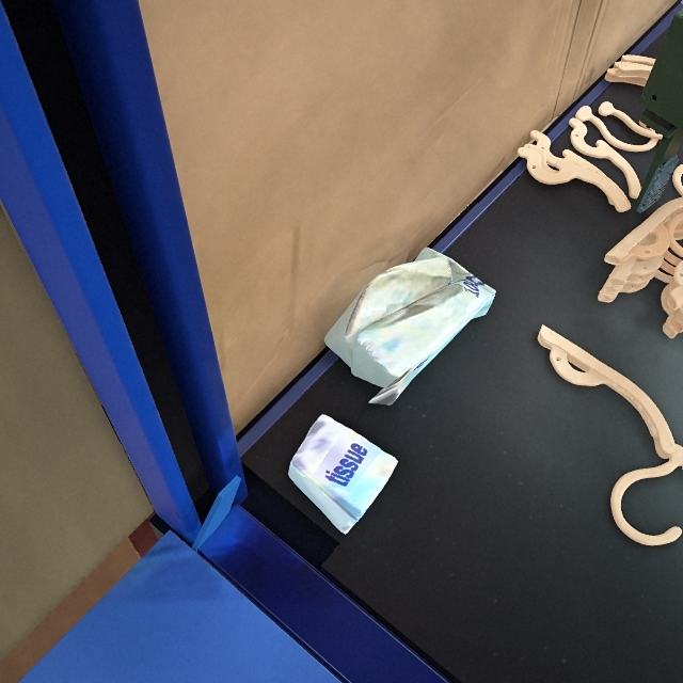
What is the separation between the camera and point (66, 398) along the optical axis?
1.217 ft

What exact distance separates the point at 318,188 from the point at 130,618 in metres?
0.287

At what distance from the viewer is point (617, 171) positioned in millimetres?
696

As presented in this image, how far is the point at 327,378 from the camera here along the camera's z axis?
0.567 metres

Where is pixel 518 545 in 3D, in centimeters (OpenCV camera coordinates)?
(11.5, 13.3, 49.6)

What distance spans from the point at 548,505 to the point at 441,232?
0.876 ft

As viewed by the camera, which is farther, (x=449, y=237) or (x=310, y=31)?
(x=449, y=237)

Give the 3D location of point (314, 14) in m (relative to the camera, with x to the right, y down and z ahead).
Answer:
(-0.013, -0.155, 0.360)

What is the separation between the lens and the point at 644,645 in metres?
0.462

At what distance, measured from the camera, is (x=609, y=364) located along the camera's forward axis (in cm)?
57.7

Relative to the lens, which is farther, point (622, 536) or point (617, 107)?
point (617, 107)

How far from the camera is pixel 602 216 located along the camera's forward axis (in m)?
0.664

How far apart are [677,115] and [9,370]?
45.7 cm

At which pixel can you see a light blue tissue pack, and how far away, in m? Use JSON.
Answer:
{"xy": [376, 331], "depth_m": 0.528}

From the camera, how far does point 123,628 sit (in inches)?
18.26

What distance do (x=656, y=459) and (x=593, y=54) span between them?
0.420 meters

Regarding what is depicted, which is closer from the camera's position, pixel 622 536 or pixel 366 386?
pixel 622 536

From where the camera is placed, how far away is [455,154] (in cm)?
60.3

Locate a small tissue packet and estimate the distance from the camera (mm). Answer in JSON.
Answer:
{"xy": [363, 471], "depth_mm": 502}
